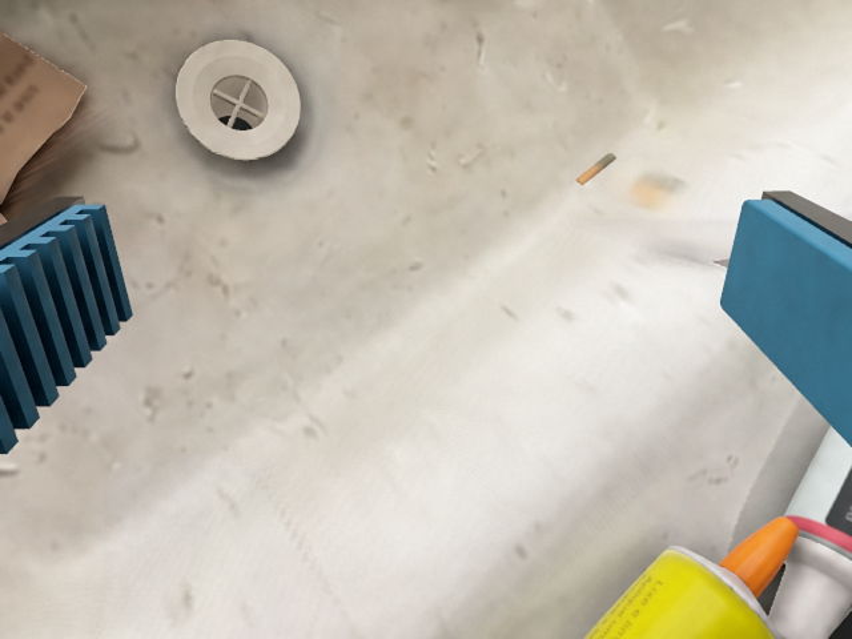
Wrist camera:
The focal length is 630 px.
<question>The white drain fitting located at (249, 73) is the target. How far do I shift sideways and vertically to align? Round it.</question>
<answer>8 cm to the left and 0 cm up should do it.</answer>
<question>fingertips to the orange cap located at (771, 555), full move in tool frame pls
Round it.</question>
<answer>It needs 9 cm to the right, 10 cm down and 4 cm forward.</answer>
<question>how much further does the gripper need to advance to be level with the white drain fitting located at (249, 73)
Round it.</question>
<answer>That'd be 21 cm.</answer>
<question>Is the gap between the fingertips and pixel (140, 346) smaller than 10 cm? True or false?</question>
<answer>False</answer>
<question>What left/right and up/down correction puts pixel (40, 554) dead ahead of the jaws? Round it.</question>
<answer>That's 15 cm to the left and 16 cm down.</answer>
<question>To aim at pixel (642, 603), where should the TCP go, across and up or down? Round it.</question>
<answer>The offset is 6 cm to the right and 11 cm down.</answer>
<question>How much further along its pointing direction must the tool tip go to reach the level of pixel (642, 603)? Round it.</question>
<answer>Roughly 3 cm.</answer>
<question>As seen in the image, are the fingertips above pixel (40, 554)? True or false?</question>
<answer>True.</answer>
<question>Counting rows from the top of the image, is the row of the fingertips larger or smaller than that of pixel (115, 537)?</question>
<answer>The row number is smaller for the fingertips.</answer>
